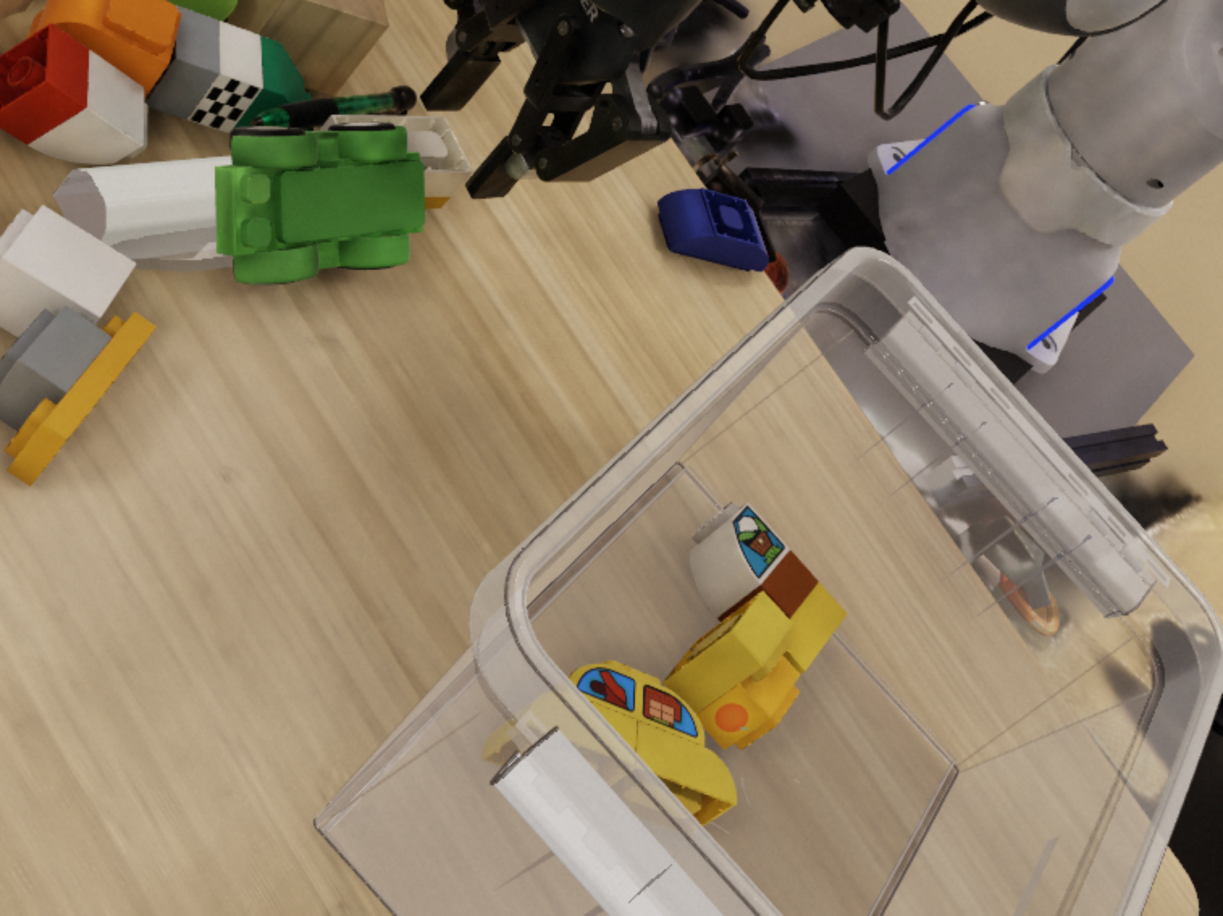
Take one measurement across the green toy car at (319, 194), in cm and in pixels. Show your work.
Physical size ≈ 5.6 cm
Endpoints: (317, 131), (322, 267)
Size in pixels = √((322 - 317)² + (267 - 131)²) = 136 px
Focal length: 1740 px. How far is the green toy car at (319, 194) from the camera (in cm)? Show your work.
Depth = focal length × physical size / size in pixels = 1740 × 5.6 / 136 = 71.6 cm
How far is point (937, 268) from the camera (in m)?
1.10
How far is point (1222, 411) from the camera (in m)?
1.45
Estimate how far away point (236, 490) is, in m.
0.65
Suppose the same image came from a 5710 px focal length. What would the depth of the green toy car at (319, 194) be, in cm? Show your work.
Depth = focal length × physical size / size in pixels = 5710 × 5.6 / 136 = 235.1 cm
